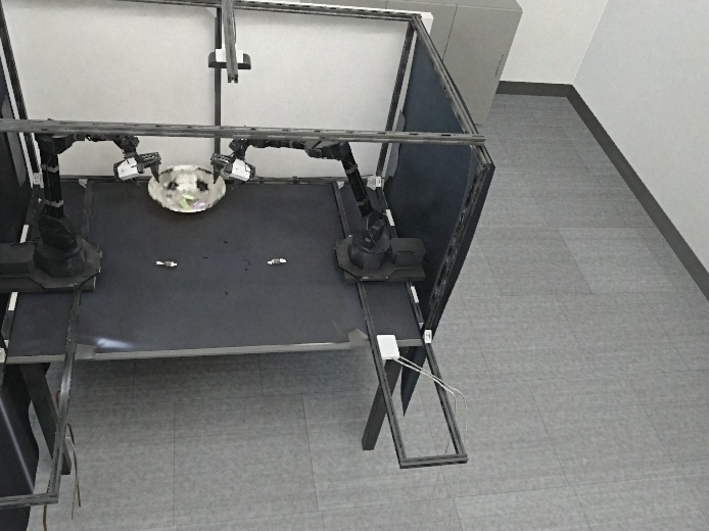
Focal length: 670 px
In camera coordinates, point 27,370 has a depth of 1.89 meters.
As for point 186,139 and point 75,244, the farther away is point 186,139.
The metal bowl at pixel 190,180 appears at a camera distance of 2.36 meters.
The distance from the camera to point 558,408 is 2.86 meters.
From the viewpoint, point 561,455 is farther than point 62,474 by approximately 0.37 meters.
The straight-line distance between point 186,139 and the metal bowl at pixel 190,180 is 0.14 meters.
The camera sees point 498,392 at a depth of 2.87 meters.
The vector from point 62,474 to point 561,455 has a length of 1.89 meters.
